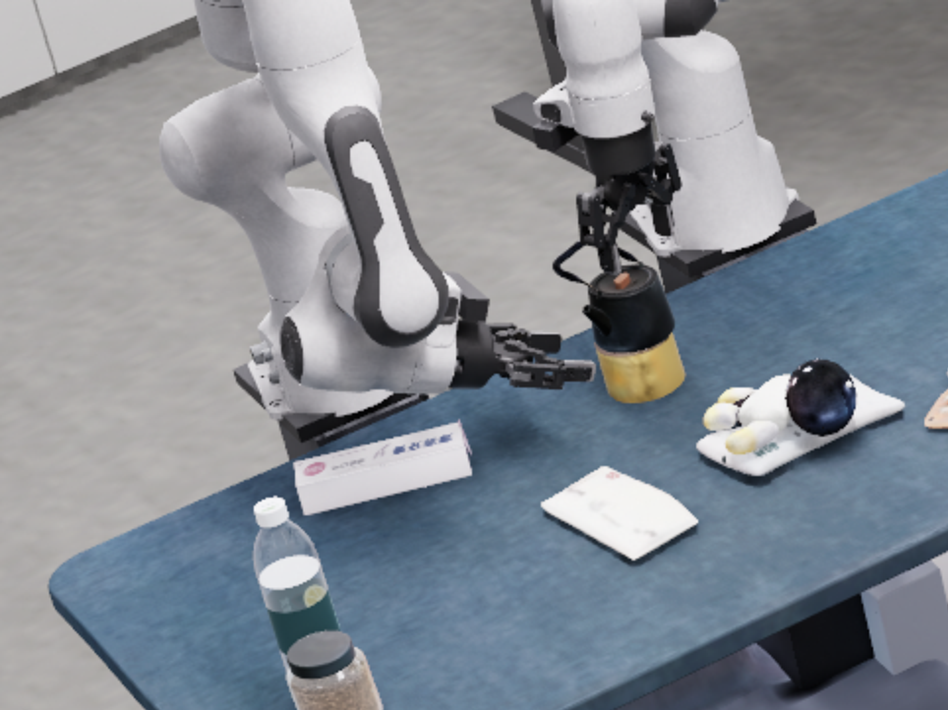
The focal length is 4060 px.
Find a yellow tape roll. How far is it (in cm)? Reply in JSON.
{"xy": [653, 374], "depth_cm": 442.6}
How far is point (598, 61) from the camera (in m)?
4.223
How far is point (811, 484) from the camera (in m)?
4.196
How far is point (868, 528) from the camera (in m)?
4.092
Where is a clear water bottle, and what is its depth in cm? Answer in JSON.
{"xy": [301, 581], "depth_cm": 395.9}
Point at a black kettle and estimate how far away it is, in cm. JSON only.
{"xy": [648, 315], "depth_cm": 440.3}
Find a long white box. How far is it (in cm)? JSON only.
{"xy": [433, 465], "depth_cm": 436.7}
